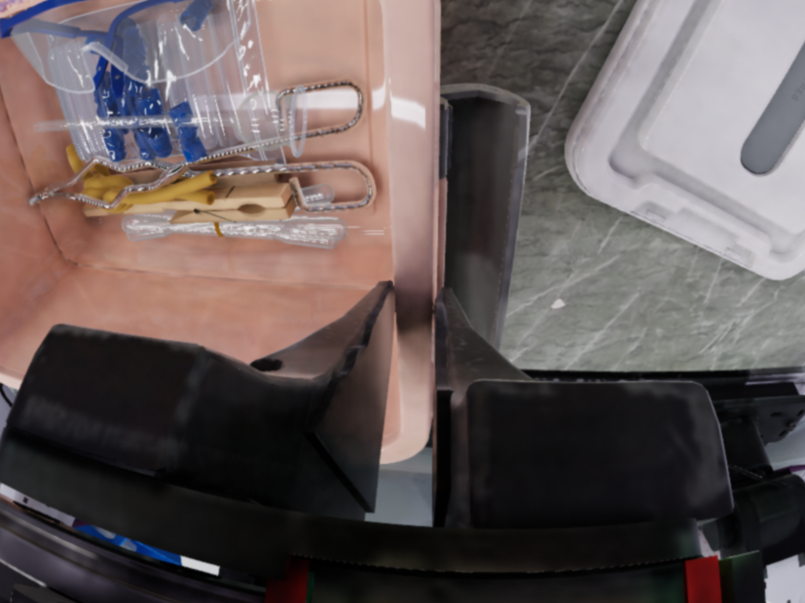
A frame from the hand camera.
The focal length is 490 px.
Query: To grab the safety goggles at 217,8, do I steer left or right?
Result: left
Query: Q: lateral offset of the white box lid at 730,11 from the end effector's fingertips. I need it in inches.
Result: right by 5.8 in
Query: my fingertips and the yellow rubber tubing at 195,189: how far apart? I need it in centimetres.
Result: 17.6 cm
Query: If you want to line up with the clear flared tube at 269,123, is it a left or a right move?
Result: left
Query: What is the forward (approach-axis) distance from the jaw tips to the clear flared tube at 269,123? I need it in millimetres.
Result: 96 mm
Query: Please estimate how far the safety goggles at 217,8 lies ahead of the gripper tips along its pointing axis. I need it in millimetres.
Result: 118 mm
